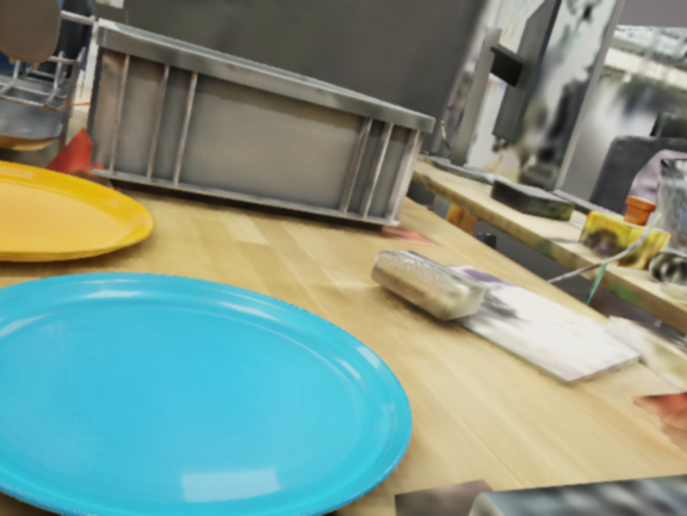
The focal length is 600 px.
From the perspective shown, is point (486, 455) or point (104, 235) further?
point (104, 235)

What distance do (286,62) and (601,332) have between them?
134.4 cm

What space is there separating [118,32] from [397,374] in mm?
322

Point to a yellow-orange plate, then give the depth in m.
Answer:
[72,209], 0.407 m

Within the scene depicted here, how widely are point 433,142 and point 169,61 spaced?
1466 mm

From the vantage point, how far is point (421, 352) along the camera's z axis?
33.4cm

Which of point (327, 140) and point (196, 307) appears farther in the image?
point (327, 140)

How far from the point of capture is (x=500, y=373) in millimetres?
335

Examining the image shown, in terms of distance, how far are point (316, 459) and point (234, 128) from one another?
354 mm

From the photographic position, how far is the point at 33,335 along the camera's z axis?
9.71 inches

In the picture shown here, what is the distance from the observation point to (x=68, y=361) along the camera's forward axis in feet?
0.770

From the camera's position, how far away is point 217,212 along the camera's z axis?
50.8 centimetres

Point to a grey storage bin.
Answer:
(340, 169)

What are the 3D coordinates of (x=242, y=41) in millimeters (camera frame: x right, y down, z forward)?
(-256, -554, 1548)

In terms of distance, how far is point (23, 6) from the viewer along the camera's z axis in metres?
0.408

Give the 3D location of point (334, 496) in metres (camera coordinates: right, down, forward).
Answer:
(-0.003, 0.073, 0.184)

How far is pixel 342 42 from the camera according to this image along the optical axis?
5.377 ft

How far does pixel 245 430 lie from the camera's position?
0.720ft

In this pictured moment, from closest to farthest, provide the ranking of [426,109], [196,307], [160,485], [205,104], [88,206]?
[160,485] → [196,307] → [88,206] → [205,104] → [426,109]

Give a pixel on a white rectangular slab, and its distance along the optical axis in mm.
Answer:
[534,326], 417 mm

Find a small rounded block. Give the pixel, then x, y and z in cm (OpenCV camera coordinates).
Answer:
(434, 294), at (5.8, 2.3, 37.6)
